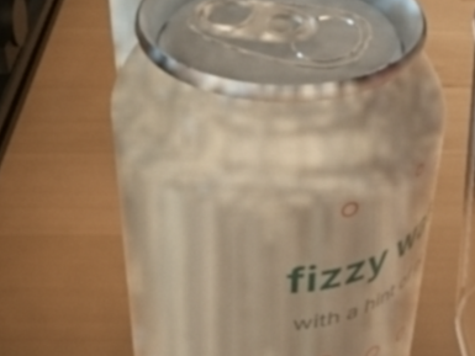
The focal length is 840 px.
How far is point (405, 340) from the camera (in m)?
0.18
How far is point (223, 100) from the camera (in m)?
0.14
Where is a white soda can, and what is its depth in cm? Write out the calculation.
Pixel: (236, 248)
Edge pixels: (118, 195), (434, 195)
Size in pixels = 434 - 118 = 316 px
True size ≈ 6.0 cm
Distance from the camera = focal length · true size / size in pixels = 840 · 6.0 / 316 = 15.9 cm
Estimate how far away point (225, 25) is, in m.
0.16
